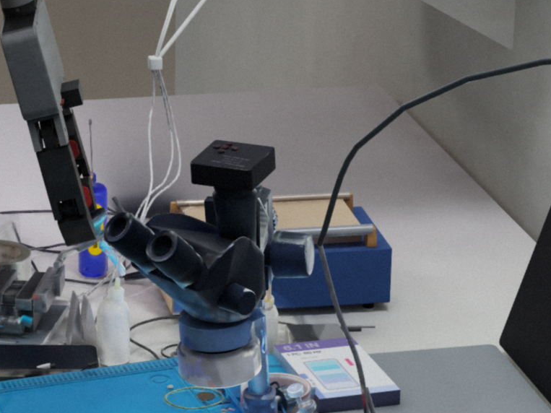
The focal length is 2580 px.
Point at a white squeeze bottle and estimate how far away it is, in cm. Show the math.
Position in the image: (117, 347)
Edge pixels: (96, 331), (129, 331)
Apparent size = 129 - 96 = 33 px
Physical size: about 4.1 cm
Distance = focal length * physical size / apparent size = 2580 * 4.1 / 33 = 320.5 cm
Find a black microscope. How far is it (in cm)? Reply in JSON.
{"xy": [220, 344], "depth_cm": 275.3}
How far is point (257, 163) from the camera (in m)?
2.688
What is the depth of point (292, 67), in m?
5.093
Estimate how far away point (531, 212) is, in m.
3.816
